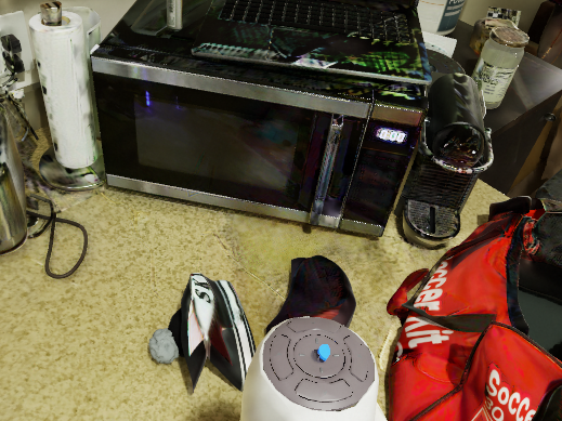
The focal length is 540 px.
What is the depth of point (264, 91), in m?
0.802
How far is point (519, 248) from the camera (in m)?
0.865
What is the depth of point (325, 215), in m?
0.945
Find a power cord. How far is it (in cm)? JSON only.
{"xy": [50, 250], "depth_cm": 89.9}
